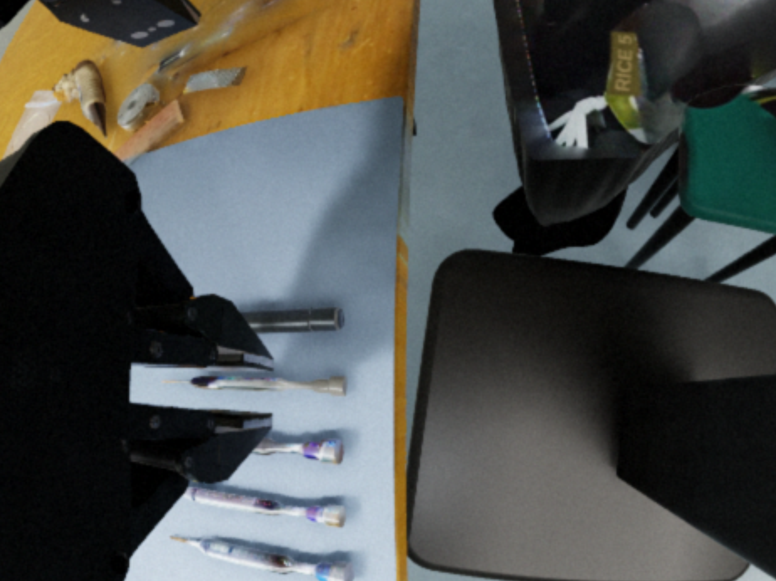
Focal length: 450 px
Which one is the hand closer to, the precision screwdriver located at (331, 516) or the awl?
precision screwdriver

State whether the plastic ruler appears left or right of the gripper.
left

Am I closer to the round metal disc or to the point at (385, 390)?
point at (385, 390)

the point at (246, 462) or the point at (707, 444) closer to fingers
point at (246, 462)

vertical offset of the plastic ruler from the tool axis in the tool frame in mm?
up 154

